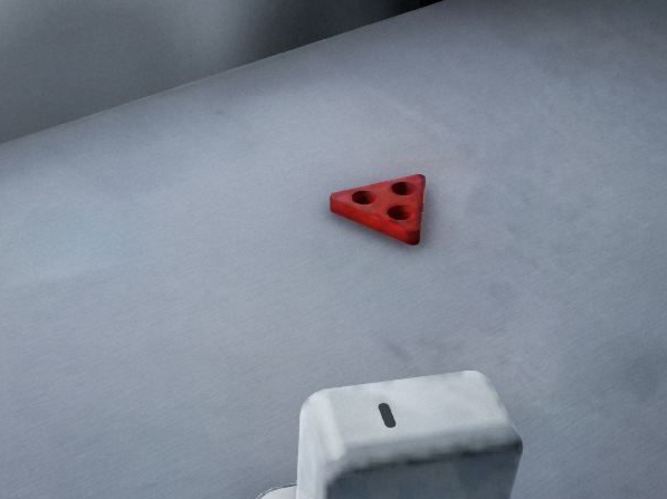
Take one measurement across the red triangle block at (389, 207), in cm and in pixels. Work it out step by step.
True span ~ 4.8 cm
Opposite edges: (329, 202), (423, 210)
Apparent span = sqrt((423 - 329)**2 + (210 - 202)**2) = 94 px
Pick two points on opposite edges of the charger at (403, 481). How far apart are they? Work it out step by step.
True span ~ 6.0 cm
Opposite edges: (296, 495), (518, 466)
Apparent span = sqrt((518 - 296)**2 + (495 - 466)**2) = 224 px
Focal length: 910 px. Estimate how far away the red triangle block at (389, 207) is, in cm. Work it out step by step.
Depth = focal length * true span / apparent span = 910 * 4.8 / 94 = 46.5 cm
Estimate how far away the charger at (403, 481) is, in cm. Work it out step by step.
Depth = focal length * true span / apparent span = 910 * 6.0 / 224 = 24.4 cm
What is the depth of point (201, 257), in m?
0.435
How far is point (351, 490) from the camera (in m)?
0.222
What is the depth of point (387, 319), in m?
0.400
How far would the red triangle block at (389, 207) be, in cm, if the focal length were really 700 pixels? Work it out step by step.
Depth = focal length * true span / apparent span = 700 * 4.8 / 94 = 35.7 cm
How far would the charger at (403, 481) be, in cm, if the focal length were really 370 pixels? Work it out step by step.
Depth = focal length * true span / apparent span = 370 * 6.0 / 224 = 9.9 cm
